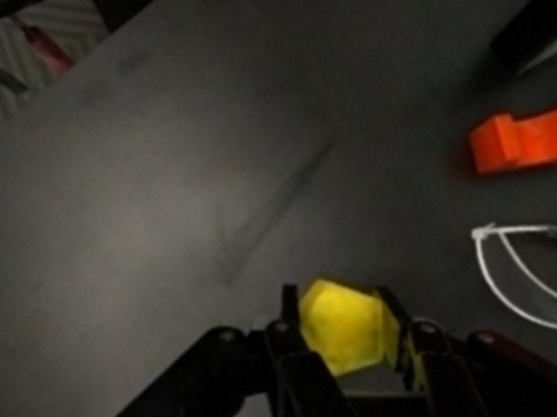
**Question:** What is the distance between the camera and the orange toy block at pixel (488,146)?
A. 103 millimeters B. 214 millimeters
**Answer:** B.

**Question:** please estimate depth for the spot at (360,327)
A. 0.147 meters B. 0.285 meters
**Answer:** A.

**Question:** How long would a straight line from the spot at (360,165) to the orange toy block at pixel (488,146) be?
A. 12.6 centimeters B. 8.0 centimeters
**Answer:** B.

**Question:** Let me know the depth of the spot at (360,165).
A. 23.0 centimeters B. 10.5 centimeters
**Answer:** A.

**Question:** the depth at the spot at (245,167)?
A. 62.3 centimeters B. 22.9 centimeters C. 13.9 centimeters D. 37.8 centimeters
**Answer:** B.

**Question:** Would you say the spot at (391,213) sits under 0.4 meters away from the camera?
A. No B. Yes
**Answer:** B.

